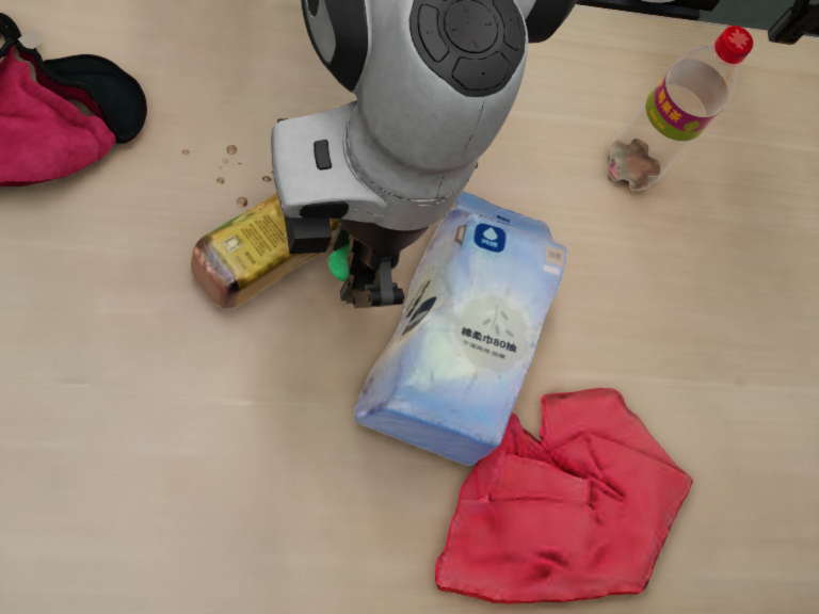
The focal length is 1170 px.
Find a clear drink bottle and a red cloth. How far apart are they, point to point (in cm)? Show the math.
Clear drink bottle: pixel (680, 116), depth ≈ 106.8 cm
Red cloth: pixel (564, 520), depth ≈ 102.3 cm
Offset in the image plane ≈ 37.9 cm
Depth offset = 106.8 - 102.3 = 4.5 cm
Total distance = √(offset in the image plane² + depth offset²) = √(37.9² + 4.5²) = 38.2 cm
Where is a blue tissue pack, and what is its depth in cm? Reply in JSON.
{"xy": [467, 356], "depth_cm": 100.4}
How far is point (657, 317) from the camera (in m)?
1.16
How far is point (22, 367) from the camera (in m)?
0.99
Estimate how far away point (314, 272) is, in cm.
108.5
